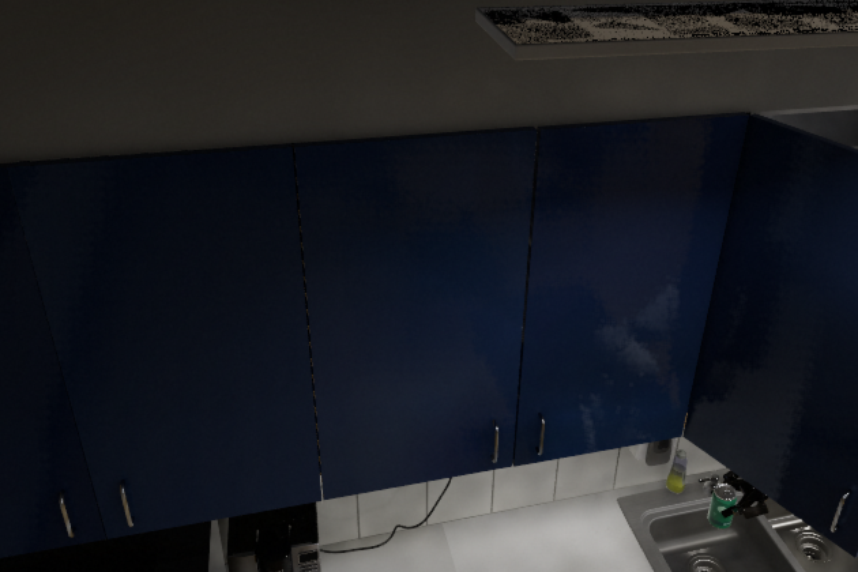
(1) the cupboard door at 124,303 broader than 110 centimetres
Solution: nope
(2) What's the range from the camera to the blue cabinet door at 825,225? A rough figure will do. Don't use digits.
Solution: one hundred fifty-four centimetres
(3) Tell me how far into the scene the cupboard door at 124,303 sits, measured from the camera. A rough figure will do. Don't use digits.
Solution: one hundred forty-three centimetres
(4) How long would a straight line from the cupboard door at 124,303 to the blue cabinet door at 825,225 be? A rough figure will do. Don't use digits.
Solution: one hundred twenty-eight centimetres
